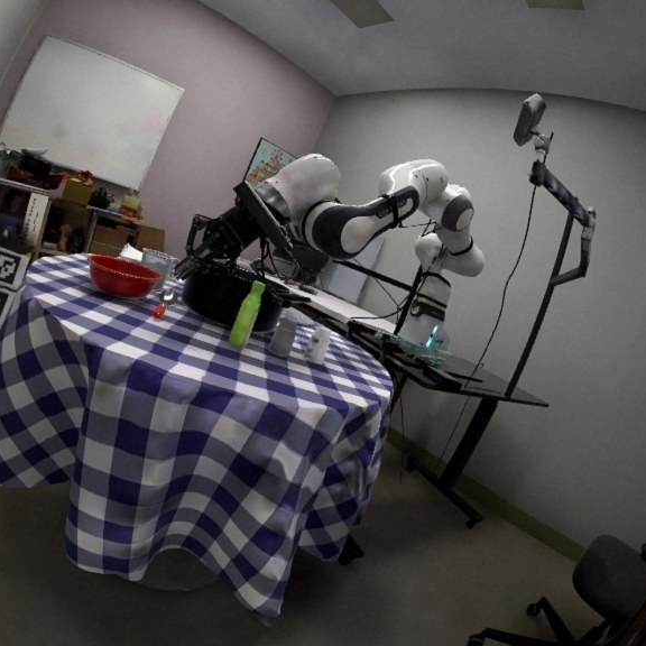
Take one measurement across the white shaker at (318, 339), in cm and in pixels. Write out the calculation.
Physical span ≈ 7.4 cm
Opposite edges: (311, 362), (323, 327)
Apparent span = √((323 − 311)² + (362 − 327)²) = 37 px
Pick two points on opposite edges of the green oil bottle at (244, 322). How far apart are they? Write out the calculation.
Physical span ≈ 12.2 cm
Opposite edges: (236, 346), (259, 281)
Apparent span = √((259 − 236)² + (346 − 281)²) = 69 px
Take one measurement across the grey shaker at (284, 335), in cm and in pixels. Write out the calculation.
Physical span ≈ 7.5 cm
Opposite edges: (277, 355), (292, 318)
Apparent span = √((292 − 277)² + (355 − 318)²) = 40 px
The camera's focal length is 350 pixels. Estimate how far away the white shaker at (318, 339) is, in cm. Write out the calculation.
Depth = focal length × physical span / apparent span = 350 × 7.4 / 37 = 70.0 cm
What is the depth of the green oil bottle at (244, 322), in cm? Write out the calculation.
Depth = focal length × physical span / apparent span = 350 × 12.2 / 69 = 61.9 cm
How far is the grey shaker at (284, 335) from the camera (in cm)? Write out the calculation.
Depth = focal length × physical span / apparent span = 350 × 7.5 / 40 = 65.6 cm
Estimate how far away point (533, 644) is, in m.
0.60
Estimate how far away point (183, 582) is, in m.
0.72
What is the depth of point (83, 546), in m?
0.36
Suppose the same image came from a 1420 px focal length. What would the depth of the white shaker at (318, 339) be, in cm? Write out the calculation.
Depth = focal length × physical span / apparent span = 1420 × 7.4 / 37 = 284.0 cm
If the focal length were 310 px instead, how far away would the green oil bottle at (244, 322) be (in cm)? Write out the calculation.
Depth = focal length × physical span / apparent span = 310 × 12.2 / 69 = 54.8 cm
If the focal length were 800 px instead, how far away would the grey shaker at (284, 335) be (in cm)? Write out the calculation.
Depth = focal length × physical span / apparent span = 800 × 7.5 / 40 = 150.0 cm
